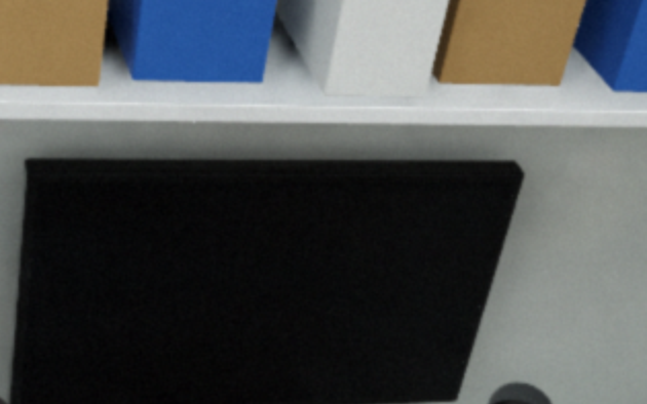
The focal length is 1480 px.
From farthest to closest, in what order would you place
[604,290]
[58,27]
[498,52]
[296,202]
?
[604,290], [296,202], [498,52], [58,27]

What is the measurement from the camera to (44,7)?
121.3 cm

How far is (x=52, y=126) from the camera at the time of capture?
4.802 feet

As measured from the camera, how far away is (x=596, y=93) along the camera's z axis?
1434 millimetres

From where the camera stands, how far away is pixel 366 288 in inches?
63.28

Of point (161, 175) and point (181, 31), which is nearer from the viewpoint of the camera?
point (181, 31)

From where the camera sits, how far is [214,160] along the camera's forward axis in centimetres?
149.1

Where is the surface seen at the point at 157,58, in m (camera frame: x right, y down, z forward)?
(-0.144, -0.124, 1.283)

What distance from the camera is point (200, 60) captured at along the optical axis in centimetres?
129.6

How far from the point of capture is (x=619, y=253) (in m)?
1.777

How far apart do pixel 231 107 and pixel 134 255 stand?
274 mm

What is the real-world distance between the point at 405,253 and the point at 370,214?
0.072m

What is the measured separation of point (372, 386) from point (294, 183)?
1.020 ft

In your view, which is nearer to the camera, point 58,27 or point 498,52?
point 58,27

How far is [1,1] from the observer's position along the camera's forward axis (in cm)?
119.9

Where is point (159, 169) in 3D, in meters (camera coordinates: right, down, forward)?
(-0.163, -0.033, 1.458)

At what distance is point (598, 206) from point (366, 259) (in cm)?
31.2
